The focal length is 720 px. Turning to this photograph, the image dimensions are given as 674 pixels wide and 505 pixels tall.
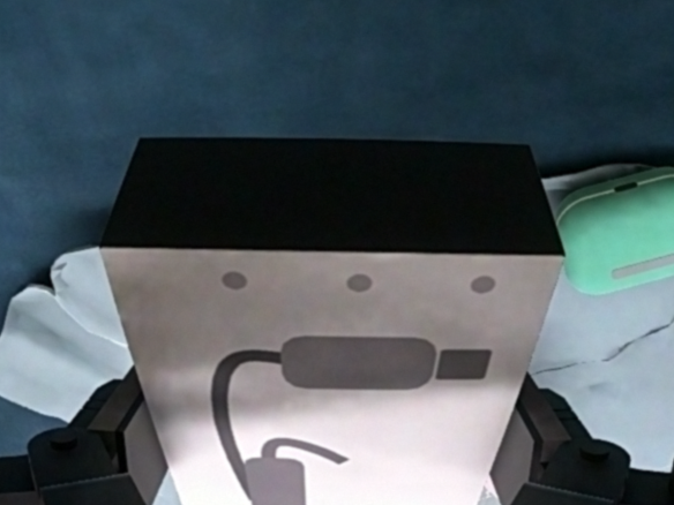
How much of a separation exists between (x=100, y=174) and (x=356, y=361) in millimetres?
168

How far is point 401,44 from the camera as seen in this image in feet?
0.703

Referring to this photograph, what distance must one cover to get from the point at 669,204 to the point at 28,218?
0.236 metres

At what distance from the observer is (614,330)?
29.5 cm

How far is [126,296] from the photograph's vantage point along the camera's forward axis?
0.106m

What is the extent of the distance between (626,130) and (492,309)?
0.157 meters

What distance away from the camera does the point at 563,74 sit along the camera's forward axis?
0.720ft

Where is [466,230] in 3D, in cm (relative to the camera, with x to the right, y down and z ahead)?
(1.9, -0.3, 10.2)

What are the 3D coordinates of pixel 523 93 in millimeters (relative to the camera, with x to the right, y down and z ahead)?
(61, -52, 225)

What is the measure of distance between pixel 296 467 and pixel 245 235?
2.37 inches

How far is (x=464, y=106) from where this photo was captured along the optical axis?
0.752ft

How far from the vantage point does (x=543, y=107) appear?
22.8cm

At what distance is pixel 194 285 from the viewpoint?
0.104 meters

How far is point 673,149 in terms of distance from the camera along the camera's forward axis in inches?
9.36

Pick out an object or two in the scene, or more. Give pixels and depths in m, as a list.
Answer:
- mint green earbud case [636, 227]: 0.226 m

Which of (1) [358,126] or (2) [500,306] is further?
(1) [358,126]
